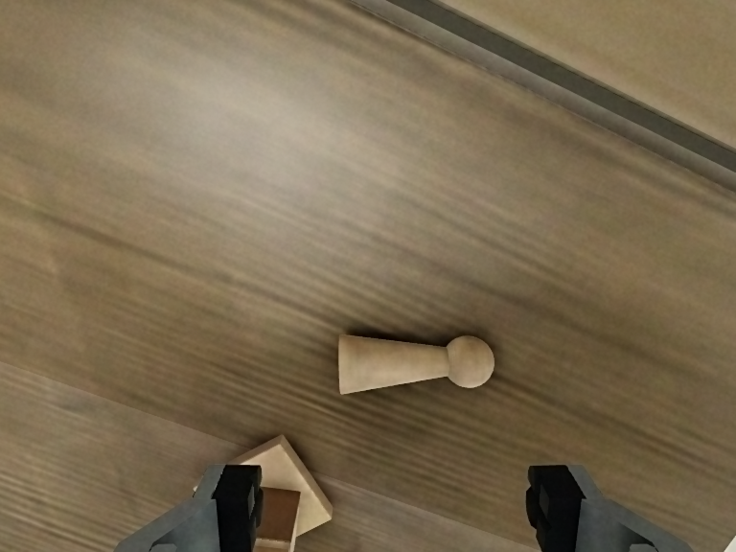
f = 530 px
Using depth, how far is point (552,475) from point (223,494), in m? about 0.088 m
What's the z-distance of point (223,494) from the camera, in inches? about 5.4 in
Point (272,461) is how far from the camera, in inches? about 9.0 in
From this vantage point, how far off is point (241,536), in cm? about 13.9 cm
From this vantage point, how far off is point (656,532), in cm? about 12.3 cm
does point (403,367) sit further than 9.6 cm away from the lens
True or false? true
